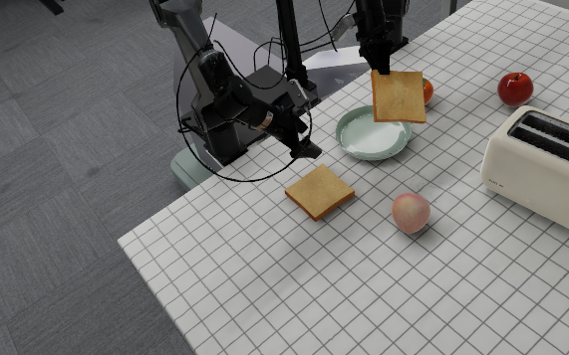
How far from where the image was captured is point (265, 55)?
161.8 cm

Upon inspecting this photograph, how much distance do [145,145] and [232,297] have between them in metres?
1.652

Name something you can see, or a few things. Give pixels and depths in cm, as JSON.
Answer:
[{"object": "pink peach", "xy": [406, 205], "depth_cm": 100.8}, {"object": "red apple", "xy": [510, 93], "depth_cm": 119.8}, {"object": "pale green plate", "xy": [354, 137], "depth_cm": 124.8}]

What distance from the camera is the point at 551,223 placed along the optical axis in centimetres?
101.3

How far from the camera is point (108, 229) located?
7.123 feet

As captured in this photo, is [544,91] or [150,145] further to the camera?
[150,145]

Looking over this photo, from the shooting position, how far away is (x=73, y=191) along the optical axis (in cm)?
236.0

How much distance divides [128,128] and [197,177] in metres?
0.714

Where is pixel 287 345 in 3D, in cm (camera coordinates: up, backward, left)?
(-30.7, -92.7, -0.5)

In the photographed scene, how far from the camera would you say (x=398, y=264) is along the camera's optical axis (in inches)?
39.56

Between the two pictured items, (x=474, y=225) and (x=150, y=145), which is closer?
(x=474, y=225)

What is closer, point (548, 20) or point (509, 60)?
point (509, 60)

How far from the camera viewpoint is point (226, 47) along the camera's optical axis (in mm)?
1690

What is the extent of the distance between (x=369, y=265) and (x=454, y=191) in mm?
258

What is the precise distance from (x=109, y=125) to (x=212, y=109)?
5.476ft

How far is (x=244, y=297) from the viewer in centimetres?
100.4

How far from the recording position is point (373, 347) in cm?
90.2

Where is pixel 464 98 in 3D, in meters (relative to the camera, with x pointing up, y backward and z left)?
(0.200, -1.286, -0.456)
